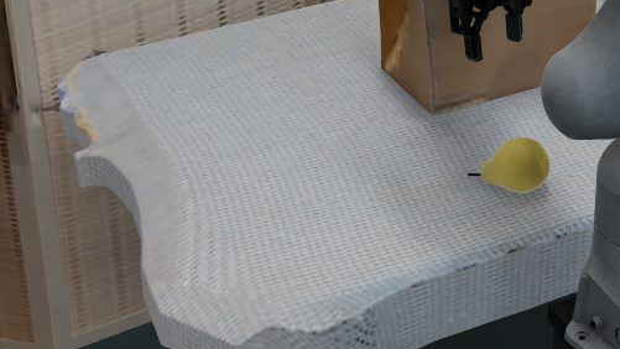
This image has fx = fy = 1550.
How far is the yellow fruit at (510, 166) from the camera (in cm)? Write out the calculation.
Physical size: about 7.1 cm
Edges: (503, 187), (521, 137)
Size in pixels = sqrt((521 - 503)^2 + (187 - 137)^2) = 53 px
Depth = focal length * physical size / size in pixels = 1550 * 7.1 / 53 = 207.6 cm
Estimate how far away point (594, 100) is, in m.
1.618
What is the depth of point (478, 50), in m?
2.060
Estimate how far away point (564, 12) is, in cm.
231.4
